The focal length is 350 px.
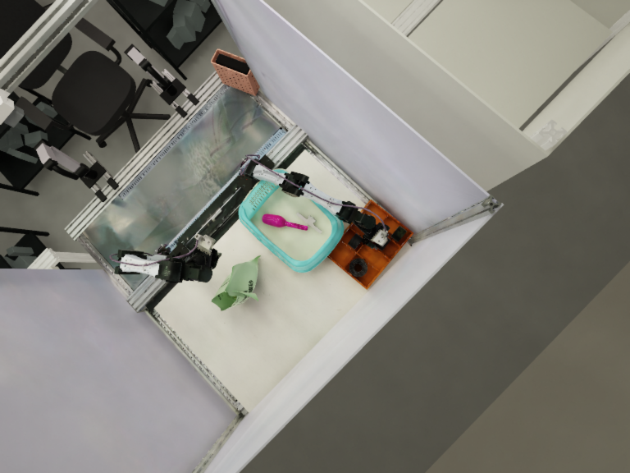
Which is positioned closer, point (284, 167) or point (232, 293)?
point (232, 293)

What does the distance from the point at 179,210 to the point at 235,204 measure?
29.4cm

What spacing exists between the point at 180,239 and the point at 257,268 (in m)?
0.430

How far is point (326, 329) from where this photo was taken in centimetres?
167.0

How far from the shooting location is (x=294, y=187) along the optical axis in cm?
145.8

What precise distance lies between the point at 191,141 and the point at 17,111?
100.5 cm

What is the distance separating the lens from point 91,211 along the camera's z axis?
6.113ft

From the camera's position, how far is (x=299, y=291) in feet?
5.578

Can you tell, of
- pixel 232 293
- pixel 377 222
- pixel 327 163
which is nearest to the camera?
pixel 232 293

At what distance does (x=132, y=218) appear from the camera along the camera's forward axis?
1822mm

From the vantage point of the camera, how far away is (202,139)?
5.964ft

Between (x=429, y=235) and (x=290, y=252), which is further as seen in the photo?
(x=290, y=252)

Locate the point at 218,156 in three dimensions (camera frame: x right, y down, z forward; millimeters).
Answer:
(-493, -409, 1800)

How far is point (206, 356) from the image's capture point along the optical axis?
1722 mm

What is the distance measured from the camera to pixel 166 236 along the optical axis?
1.793 metres

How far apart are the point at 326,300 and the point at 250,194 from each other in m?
0.620

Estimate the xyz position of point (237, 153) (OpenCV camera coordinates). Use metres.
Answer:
(-0.395, -0.420, 1.789)
